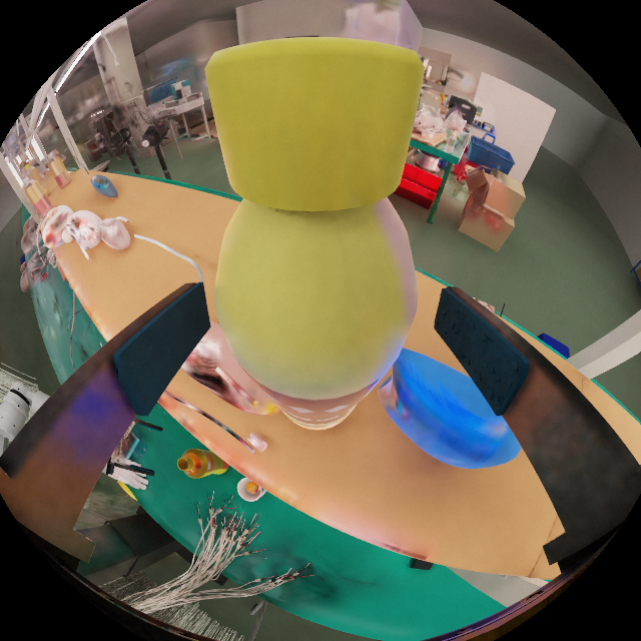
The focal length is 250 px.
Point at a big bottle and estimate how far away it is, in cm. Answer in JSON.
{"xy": [347, 321], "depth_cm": 5.1}
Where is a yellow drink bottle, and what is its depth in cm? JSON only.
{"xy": [194, 469], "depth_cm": 41.6}
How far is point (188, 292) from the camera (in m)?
0.08
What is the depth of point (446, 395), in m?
0.12
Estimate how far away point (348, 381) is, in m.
0.07
